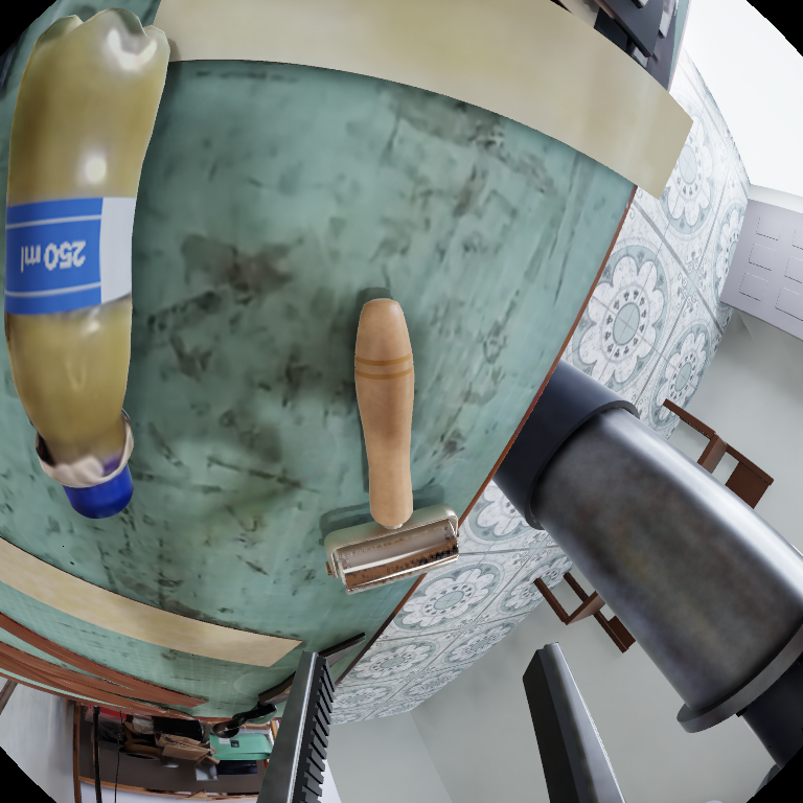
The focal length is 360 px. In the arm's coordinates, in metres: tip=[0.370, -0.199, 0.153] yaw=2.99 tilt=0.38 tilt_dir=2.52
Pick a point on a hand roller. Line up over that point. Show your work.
Hand roller: pixel (377, 364)
Going straight down, the gripper lands at: (348, 461)
Gap right in the image ≈ 0.011 m
Gap up in the image ≈ 0.061 m
Image right, in the arm's axes = (cos(yaw), sin(yaw)) = (cos(2.99), sin(2.99)) = (-0.989, 0.151)
Image up, in the arm's axes = (-sin(yaw), cos(yaw)) = (-0.151, -0.989)
Move = gap right × image right + gap up × image up = 0.011 × (-0.989, 0.151) + 0.061 × (-0.151, -0.989) = (-0.020, -0.059) m
New position = tip + move = (0.370, -0.199) + (-0.020, -0.059) = (0.350, -0.258) m
Length of the move = √((-0.020)² + (-0.059)²) = 0.062 m
Lined up before moving (within 0.02 m)? 0.062 ≥ 0.02, so no
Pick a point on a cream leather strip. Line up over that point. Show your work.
Cream leather strip: pixel (144, 617)
Going straight down, the gripper lands at: (348, 461)
Gap right in the image ≈ -0.171 m
Gap up in the image ≈ -0.112 m
Image right, in the arm's axes = (cos(yaw), sin(yaw)) = (cos(2.99), sin(2.99)) = (-0.989, 0.151)
Image up, in the arm's axes = (-sin(yaw), cos(yaw)) = (-0.151, -0.989)
Move = gap right × image right + gap up × image up = -0.171 × (-0.989, 0.151) + (-0.112) × (-0.151, -0.989) = (0.186, 0.085) m
New position = tip + move = (0.370, -0.199) + (0.186, 0.085) = (0.556, -0.114) m
Length of the move = √(0.186² + 0.085²) = 0.205 m
Lined up before moving (within 0.02 m)? 0.205 ≥ 0.02, so no
